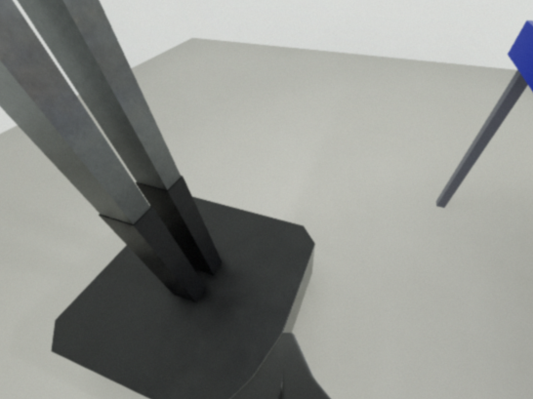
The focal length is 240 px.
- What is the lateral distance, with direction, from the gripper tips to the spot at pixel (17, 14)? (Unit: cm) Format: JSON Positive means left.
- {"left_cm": 27.3}
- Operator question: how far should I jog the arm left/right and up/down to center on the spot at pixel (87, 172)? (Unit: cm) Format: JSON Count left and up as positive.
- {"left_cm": 29.4, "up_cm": 5.0}
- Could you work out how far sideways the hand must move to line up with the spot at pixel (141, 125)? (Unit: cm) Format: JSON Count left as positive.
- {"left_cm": 25.0}
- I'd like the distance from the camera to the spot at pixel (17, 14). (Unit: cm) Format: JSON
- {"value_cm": 24.2}
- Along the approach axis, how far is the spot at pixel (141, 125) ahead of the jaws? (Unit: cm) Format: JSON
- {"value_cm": 35.2}
